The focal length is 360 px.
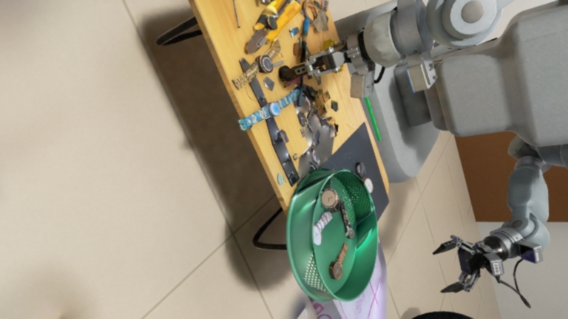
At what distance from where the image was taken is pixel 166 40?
71.1 centimetres

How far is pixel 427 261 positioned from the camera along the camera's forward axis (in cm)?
189.9

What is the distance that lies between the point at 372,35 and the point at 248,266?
63.1cm

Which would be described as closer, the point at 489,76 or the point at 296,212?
the point at 296,212

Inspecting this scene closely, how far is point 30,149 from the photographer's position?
0.569 metres

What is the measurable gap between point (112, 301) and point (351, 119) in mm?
643

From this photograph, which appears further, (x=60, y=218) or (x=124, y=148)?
(x=124, y=148)

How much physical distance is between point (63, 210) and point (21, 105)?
182 millimetres

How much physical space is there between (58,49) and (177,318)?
561mm

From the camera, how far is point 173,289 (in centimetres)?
73.5

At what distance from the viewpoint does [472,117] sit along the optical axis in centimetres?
88.2

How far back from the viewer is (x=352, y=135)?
2.867 ft

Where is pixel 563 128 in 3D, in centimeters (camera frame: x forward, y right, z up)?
(77.5, 61.0, 6.8)

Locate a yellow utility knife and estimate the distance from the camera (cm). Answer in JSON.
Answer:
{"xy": [285, 11], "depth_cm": 69.5}

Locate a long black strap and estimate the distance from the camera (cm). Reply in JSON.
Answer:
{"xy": [285, 161], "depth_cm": 66.1}

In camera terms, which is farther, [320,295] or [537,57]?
[537,57]

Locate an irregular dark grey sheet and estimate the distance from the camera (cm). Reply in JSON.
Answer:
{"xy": [310, 109], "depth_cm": 74.6}

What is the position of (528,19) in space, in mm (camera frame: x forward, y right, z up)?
(744, 511, 293)

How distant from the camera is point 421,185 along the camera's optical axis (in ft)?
6.394

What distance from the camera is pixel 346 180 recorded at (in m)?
0.785

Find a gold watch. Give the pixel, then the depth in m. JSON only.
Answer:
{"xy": [239, 81], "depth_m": 0.588}
